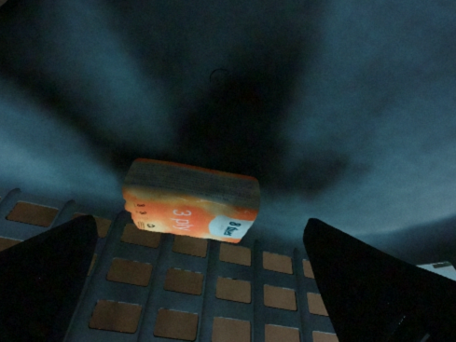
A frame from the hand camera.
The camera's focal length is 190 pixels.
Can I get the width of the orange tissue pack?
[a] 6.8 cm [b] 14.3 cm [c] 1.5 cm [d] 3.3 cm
[a]
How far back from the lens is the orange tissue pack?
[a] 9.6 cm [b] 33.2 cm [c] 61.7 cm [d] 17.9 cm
[a]
